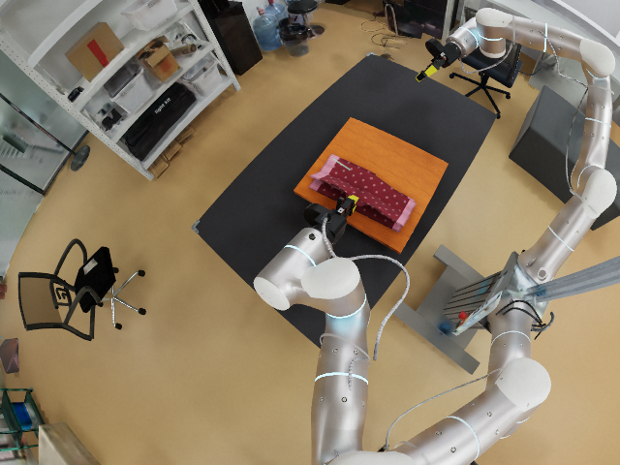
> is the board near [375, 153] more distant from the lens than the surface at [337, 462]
Yep
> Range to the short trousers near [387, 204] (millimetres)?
806 millimetres
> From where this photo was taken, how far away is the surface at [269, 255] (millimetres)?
914 millimetres
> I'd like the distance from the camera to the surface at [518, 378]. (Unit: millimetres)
369 millimetres
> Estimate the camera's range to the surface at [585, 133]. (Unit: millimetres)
521 millimetres
